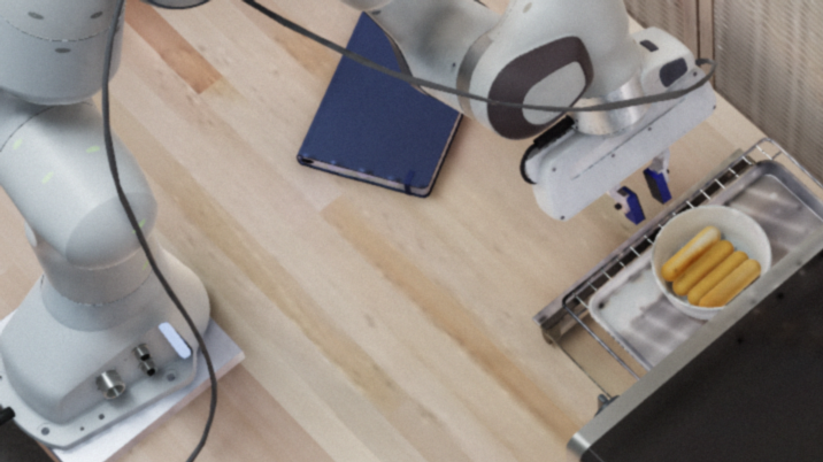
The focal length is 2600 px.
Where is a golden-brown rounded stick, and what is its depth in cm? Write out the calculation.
Location: (686, 284)
Opposite edges: (675, 293), (730, 242)
Span in pixels = sqrt((730 - 675)^2 + (293 - 242)^2) = 75 px
Actual span ≈ 7.3 cm
Depth = focal length * actual span / span in pixels = 2600 * 7.3 / 75 = 253.1 cm
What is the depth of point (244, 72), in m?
2.770
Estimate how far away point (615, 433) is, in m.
2.307
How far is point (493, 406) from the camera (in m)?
2.572
